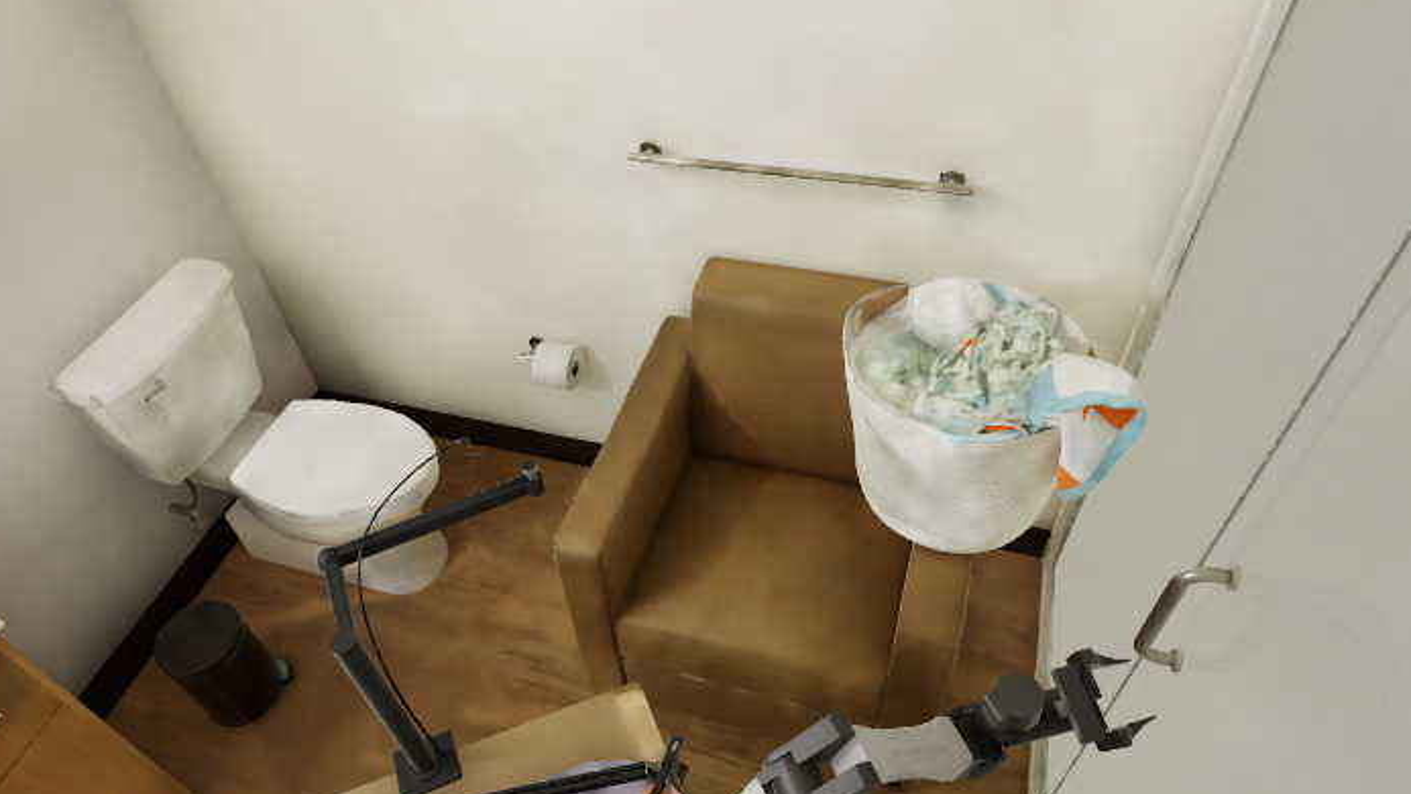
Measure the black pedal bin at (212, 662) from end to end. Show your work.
Real size ≈ 34.9 cm
Endpoints: (173, 615), (270, 709)
Size in the image = sqrt((270 - 173)^2 + (709 - 615)^2) = 135 px
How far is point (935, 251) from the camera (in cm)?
187.9
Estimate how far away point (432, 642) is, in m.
2.450
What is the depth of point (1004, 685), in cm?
113.1
